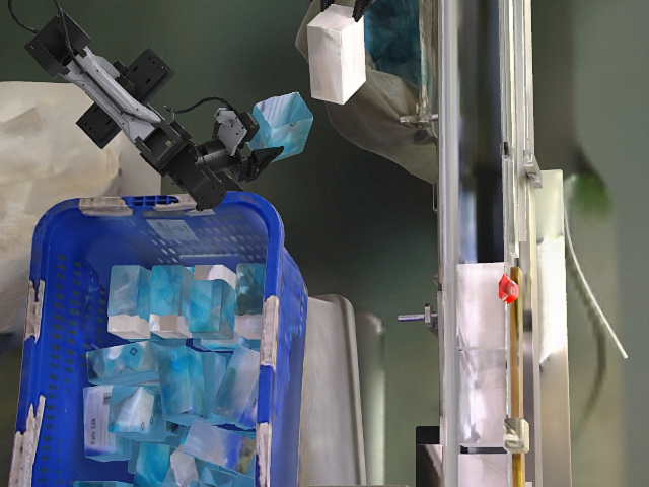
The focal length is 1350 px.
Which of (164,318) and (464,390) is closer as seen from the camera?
(464,390)

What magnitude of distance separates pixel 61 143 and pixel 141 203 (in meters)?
0.605

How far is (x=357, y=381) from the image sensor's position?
315.8 cm

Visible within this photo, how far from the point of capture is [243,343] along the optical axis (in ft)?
9.077

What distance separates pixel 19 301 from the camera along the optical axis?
3119 mm

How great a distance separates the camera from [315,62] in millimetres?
2203

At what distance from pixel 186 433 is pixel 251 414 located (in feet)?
0.461

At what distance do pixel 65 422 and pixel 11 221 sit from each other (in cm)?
62.1

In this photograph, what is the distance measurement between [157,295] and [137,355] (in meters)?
0.129

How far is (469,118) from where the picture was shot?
2403mm

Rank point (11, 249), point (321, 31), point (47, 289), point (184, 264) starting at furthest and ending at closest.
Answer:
1. point (11, 249)
2. point (184, 264)
3. point (47, 289)
4. point (321, 31)

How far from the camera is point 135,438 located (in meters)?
2.680

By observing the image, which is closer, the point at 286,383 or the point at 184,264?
the point at 286,383

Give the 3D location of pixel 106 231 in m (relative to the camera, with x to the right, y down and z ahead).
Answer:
(-0.438, -0.023, 2.719)

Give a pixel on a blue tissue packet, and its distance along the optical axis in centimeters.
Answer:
(185, 389), 265.5 centimeters

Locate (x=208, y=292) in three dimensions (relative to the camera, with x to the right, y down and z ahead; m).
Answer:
(-0.231, 0.098, 2.693)

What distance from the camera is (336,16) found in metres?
2.189

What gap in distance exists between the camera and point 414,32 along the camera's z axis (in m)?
2.684
